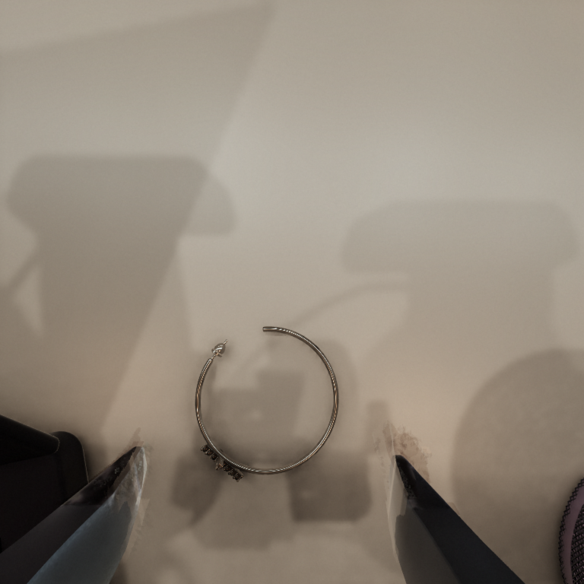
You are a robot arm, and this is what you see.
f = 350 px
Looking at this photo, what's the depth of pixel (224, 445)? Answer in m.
About 0.134 m.
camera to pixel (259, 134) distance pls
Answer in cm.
I'd say 14.3 cm.
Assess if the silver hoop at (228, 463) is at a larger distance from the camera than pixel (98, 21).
No.
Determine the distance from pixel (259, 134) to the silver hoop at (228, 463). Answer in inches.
Around 5.0 in.
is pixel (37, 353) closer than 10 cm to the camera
No.
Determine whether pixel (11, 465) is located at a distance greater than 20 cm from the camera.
No.
